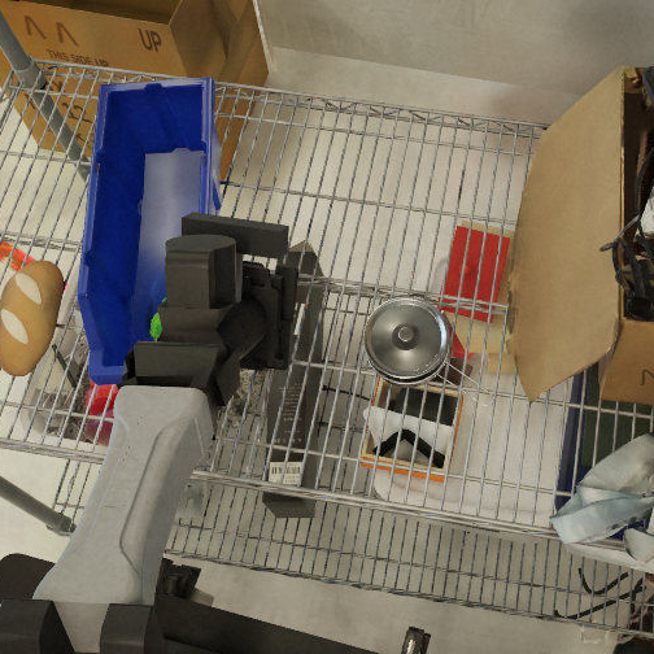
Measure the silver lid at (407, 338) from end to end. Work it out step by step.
Real span ≈ 9.8 cm
Endpoints: (363, 338), (448, 338)
Apparent span = 448 - 363 = 85 px
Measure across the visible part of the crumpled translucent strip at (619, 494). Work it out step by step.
Real span ≈ 8.0 cm
Endpoints: (600, 460), (634, 522)
Apparent span = √((634 - 600)² + (522 - 460)²) = 71 px
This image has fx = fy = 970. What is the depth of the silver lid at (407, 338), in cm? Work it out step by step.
Distance = focal length × real span / apparent span = 970 × 9.8 / 85 = 111.8 cm
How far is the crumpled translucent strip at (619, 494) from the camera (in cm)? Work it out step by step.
Distance = focal length × real span / apparent span = 970 × 8.0 / 71 = 109.3 cm
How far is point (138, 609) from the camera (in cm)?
56.7
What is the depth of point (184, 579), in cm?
103.7
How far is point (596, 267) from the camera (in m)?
1.016
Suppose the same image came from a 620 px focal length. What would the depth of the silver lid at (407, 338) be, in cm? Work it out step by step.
Distance = focal length × real span / apparent span = 620 × 9.8 / 85 = 71.5 cm
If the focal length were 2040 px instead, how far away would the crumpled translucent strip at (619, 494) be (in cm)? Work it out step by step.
Distance = focal length × real span / apparent span = 2040 × 8.0 / 71 = 229.9 cm
